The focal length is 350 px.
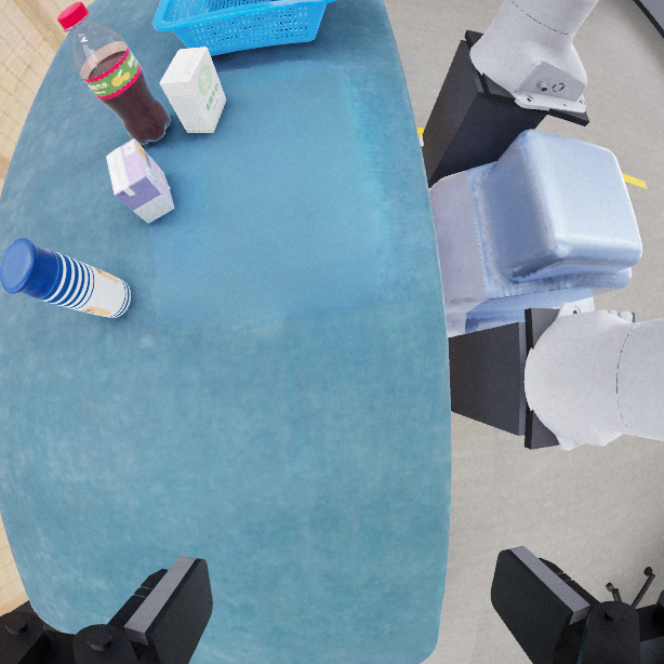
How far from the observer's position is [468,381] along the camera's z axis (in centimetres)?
54.3

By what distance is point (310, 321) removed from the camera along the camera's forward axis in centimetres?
38.0

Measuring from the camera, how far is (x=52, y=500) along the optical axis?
35.0cm

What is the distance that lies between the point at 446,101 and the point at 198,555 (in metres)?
0.854

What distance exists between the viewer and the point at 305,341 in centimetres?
37.8

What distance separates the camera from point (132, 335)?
375 millimetres

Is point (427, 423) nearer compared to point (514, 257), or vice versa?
point (427, 423)

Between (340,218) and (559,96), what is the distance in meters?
0.446

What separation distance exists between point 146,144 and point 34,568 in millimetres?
710

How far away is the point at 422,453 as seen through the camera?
1.209 feet

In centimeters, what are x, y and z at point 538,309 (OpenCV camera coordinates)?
(24.9, -2.7, 37.1)

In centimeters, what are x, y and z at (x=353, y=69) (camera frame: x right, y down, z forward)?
(3.2, -38.7, 41.5)

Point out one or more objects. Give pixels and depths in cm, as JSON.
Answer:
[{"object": "white milk carton", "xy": [197, 72], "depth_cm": 30.5}, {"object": "cola bottle", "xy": [96, 62], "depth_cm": 22.5}]

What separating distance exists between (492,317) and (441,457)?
0.467m

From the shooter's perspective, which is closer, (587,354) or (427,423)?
(587,354)

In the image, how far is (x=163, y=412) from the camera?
14.47 inches

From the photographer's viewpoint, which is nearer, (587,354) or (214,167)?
(587,354)

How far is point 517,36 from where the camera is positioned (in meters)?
0.313
